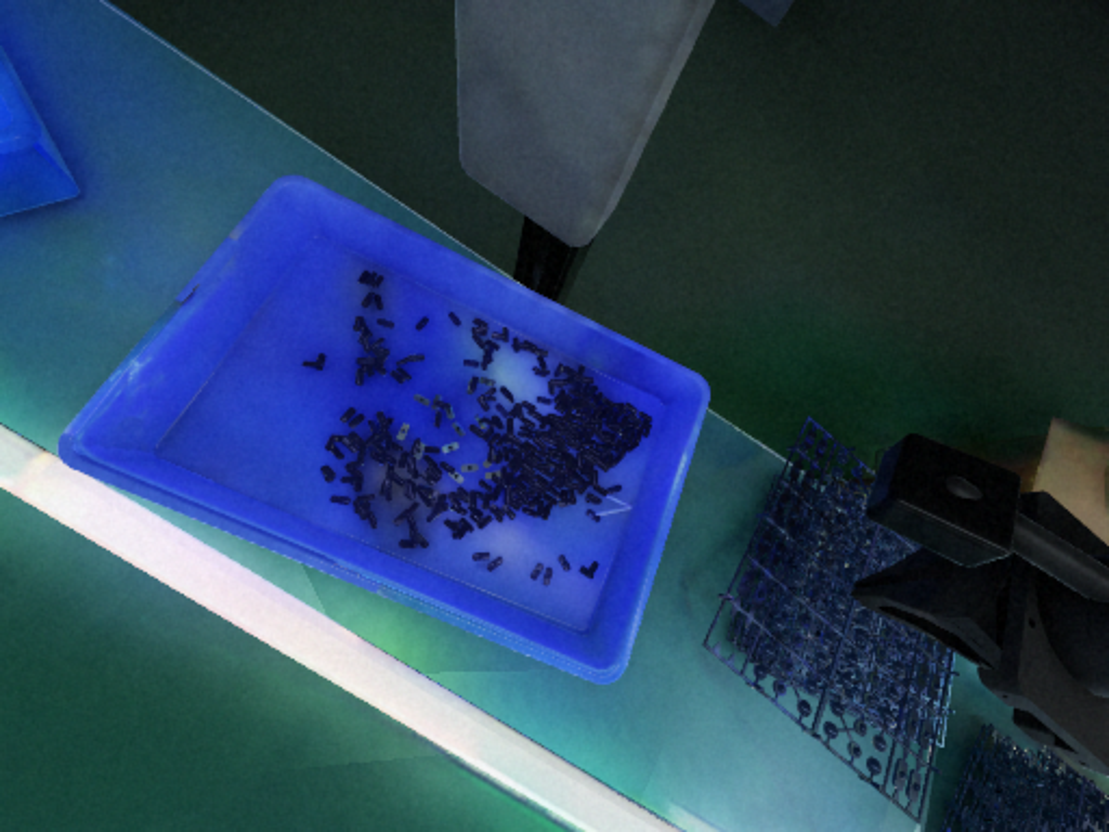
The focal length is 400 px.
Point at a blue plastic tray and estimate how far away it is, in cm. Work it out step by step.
Location: (228, 404)
Edges: (162, 312), (671, 520)
Size in the image = sqrt((671 - 162)^2 + (520 - 312)^2) = 550 px
True size: about 46.9 cm
Distance from the camera = focal length * true size / size in the image = 400 * 46.9 / 550 = 34.1 cm
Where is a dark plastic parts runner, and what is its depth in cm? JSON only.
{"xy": [804, 622], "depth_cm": 25.3}
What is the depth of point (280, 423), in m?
0.369
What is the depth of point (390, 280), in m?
0.422
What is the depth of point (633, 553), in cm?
37.8
